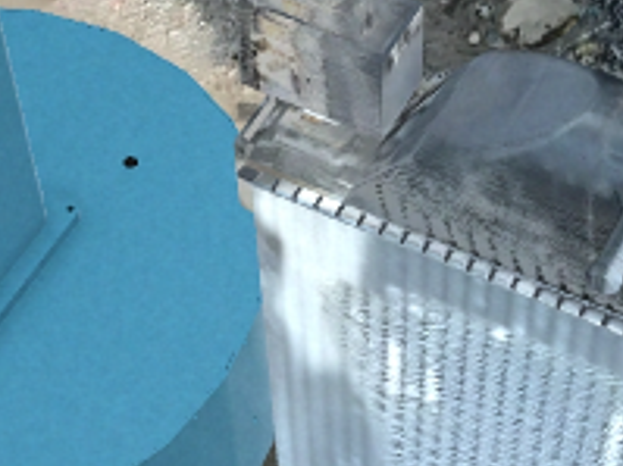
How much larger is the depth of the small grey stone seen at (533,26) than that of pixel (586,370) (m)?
The front-to-back separation from pixel (586,370) back to the small grey stone seen at (533,26) is 1.27m.
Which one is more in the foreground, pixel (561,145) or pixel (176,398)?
Of pixel (176,398) and pixel (561,145), the one nearer the lens is pixel (561,145).
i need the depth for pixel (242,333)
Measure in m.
The camera is separated from pixel (242,333) by 1.63m.
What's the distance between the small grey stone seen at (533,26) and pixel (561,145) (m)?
The small grey stone seen at (533,26) and pixel (561,145) sit about 1.41m from each other.
